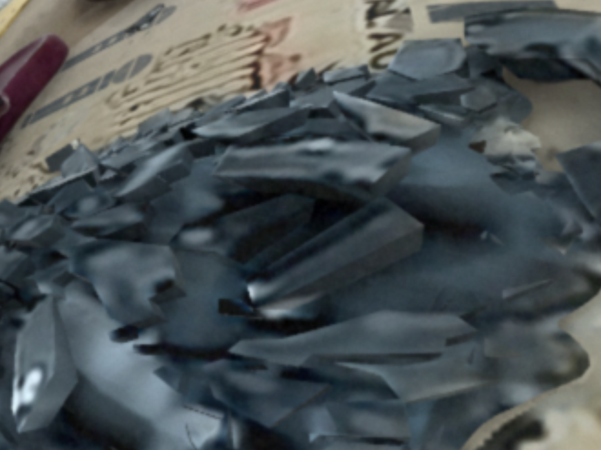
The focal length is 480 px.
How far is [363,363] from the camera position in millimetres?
68

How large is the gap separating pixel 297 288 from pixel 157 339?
2.4cm

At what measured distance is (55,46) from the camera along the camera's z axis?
8.77 inches

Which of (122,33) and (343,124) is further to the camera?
(122,33)

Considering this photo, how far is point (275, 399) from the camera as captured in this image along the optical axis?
0.214 feet

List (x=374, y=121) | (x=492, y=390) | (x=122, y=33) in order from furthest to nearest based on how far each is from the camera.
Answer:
(x=122, y=33) → (x=374, y=121) → (x=492, y=390)

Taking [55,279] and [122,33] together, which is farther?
[122,33]

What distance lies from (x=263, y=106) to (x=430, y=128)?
0.043 m

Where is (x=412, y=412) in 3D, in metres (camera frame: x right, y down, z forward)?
(0.017, 0.027, 0.065)

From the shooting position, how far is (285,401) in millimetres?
65

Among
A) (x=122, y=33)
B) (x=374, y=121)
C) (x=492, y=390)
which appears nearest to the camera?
(x=492, y=390)

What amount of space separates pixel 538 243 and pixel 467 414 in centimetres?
3.0

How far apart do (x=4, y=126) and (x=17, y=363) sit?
7.26 inches

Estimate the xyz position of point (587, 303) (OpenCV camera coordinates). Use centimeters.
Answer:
(4.8, 1.2, 6.9)

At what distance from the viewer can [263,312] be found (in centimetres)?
7.3

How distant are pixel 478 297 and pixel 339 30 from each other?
99mm

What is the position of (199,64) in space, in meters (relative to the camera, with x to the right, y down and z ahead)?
(-0.034, -0.057, 0.161)

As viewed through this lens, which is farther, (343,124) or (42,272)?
(343,124)

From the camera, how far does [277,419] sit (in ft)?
0.210

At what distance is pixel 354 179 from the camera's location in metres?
0.068

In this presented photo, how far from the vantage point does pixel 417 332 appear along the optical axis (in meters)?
0.066

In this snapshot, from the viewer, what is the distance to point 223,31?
169 millimetres
